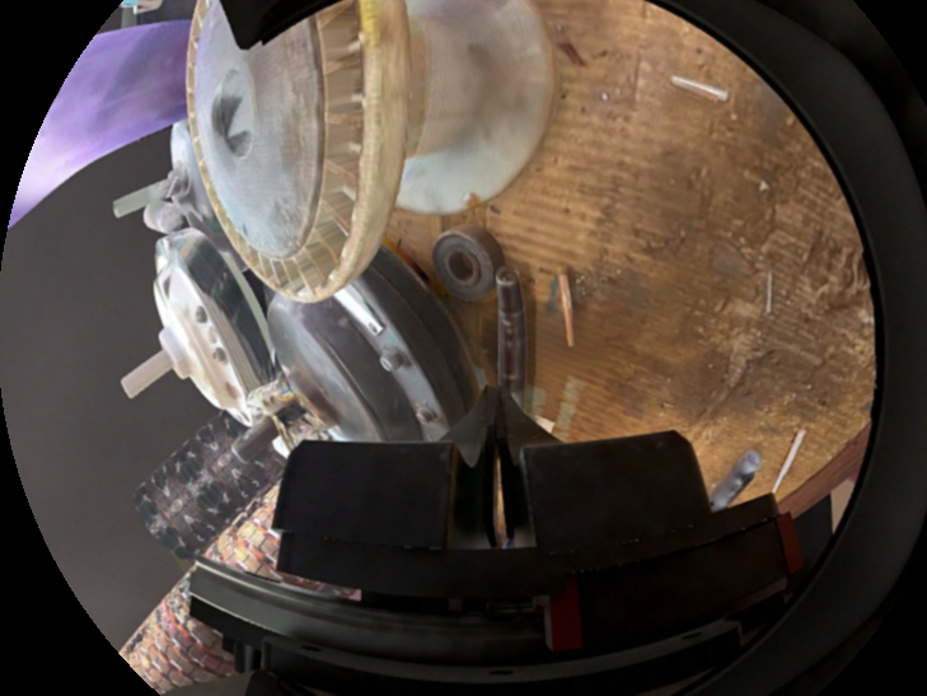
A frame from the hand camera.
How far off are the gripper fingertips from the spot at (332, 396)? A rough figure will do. My estimate: 9 cm.
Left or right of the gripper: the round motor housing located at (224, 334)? For the round motor housing located at (224, 334), it's left.
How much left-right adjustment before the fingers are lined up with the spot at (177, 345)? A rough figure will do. Roughly 23 cm to the left.
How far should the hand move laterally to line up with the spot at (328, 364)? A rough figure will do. Around 8 cm to the left.
